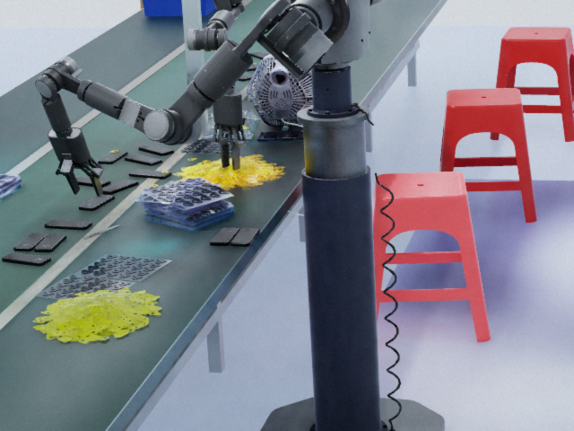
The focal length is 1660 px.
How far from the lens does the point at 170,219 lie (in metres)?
4.06

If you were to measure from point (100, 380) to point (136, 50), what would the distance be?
3071 mm

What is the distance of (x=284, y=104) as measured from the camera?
4832mm

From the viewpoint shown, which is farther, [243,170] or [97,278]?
[243,170]

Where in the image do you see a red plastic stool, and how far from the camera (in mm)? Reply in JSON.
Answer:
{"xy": [418, 212], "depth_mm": 5152}

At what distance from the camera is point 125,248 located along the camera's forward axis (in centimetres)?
390.8

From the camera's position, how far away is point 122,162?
4.63 m

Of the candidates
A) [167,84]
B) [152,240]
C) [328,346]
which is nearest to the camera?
[152,240]

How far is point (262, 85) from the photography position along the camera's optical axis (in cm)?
488.9

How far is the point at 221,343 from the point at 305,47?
5.059ft

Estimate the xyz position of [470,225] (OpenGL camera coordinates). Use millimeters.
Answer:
(570, -32, -5166)

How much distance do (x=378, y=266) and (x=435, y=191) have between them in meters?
0.29

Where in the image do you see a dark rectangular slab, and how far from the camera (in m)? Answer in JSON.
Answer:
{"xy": [224, 233], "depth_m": 3.952}

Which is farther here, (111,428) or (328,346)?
(328,346)

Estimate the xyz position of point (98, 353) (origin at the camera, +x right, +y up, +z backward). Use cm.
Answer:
(-37.4, -27.3, -328.9)

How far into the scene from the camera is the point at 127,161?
4642 mm

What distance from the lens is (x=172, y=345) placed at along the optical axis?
330.9 cm

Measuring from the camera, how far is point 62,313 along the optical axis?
3.48m

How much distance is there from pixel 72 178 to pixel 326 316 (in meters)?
0.75
